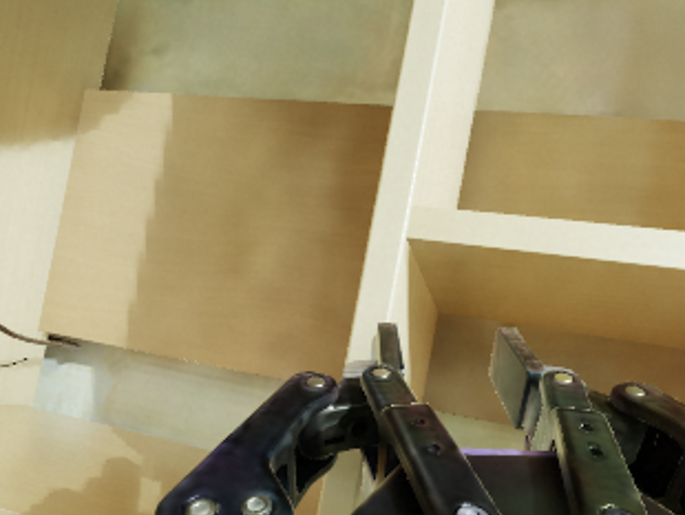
Check whether the distance from the camera to the spot at <356, 321> exceeds 50 cm.
A. No B. Yes
A

So which is further, the spot at <104, 246> or the spot at <219, 487>?
A. the spot at <219, 487> B. the spot at <104, 246>
B

If you measured from the camera, would the spot at <420, 211> or the spot at <228, 155> be closer?
A. the spot at <228, 155> B. the spot at <420, 211>
B

How far away from the viewer does the spot at <173, 469> sit?
A. 36 cm B. 23 cm
A

